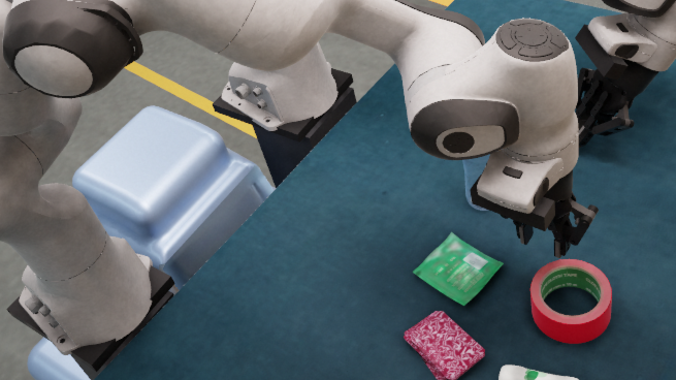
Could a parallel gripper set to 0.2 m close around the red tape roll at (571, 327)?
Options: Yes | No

Yes

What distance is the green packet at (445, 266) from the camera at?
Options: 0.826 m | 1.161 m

1.161 m

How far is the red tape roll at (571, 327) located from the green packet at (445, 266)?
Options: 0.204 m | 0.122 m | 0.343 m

0.204 m

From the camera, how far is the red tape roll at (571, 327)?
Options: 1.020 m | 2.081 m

1.020 m

